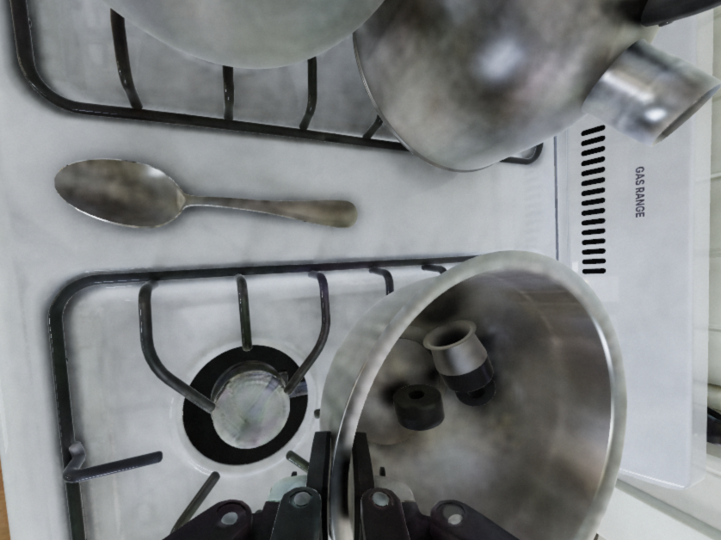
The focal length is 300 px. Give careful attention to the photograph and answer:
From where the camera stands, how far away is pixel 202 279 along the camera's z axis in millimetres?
218

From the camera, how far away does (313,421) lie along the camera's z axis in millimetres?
266

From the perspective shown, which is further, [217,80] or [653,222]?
[653,222]

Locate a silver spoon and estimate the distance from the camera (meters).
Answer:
(114,201), 0.182 meters

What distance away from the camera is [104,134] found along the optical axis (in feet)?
0.615

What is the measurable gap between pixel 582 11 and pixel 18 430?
0.384m

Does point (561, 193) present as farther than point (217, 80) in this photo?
Yes

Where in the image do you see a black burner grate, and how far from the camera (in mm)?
[46, 92], 174 mm

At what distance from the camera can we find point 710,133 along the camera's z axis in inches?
12.61

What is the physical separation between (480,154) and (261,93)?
0.603ft

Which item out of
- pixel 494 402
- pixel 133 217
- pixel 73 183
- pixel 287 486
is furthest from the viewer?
pixel 494 402

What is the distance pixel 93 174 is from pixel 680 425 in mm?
537

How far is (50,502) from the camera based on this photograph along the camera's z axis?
166 millimetres

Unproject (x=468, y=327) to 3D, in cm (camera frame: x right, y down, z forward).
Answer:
(7.4, 4.1, 21.5)

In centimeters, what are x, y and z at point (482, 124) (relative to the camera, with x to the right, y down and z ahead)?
(7.7, -9.3, 20.8)

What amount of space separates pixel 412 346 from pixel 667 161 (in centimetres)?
31.8

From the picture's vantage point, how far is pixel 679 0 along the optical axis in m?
0.164

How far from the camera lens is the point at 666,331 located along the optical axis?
1.048 feet

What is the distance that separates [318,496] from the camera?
0.272 ft
